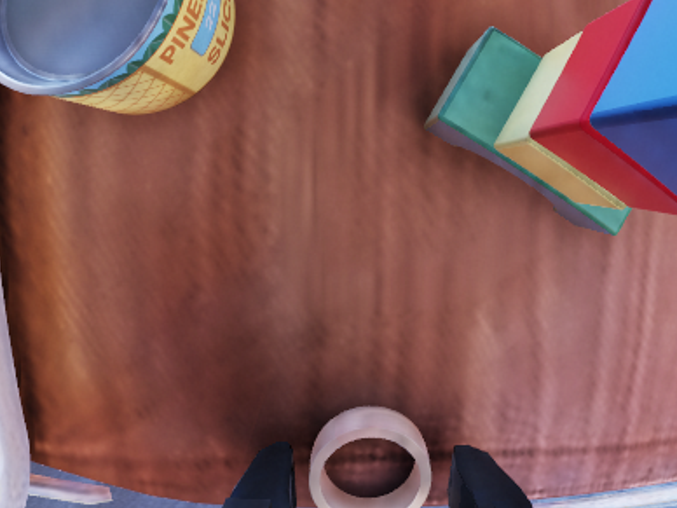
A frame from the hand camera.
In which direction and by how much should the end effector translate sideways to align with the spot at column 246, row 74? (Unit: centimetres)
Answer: Approximately 4.0 centimetres to the left.
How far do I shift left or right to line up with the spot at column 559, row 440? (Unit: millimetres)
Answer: Roughly 71 millimetres to the right.
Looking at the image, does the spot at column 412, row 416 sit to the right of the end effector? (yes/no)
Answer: yes
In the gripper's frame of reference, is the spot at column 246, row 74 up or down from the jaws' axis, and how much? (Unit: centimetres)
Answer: You'd move 13.3 centimetres up.
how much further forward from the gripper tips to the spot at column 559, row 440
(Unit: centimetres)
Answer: Around 1.2 centimetres to go.
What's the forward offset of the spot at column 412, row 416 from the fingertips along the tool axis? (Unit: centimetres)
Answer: 1.2 centimetres.
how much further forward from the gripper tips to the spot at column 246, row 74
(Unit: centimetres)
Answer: Around 1.0 centimetres forward.
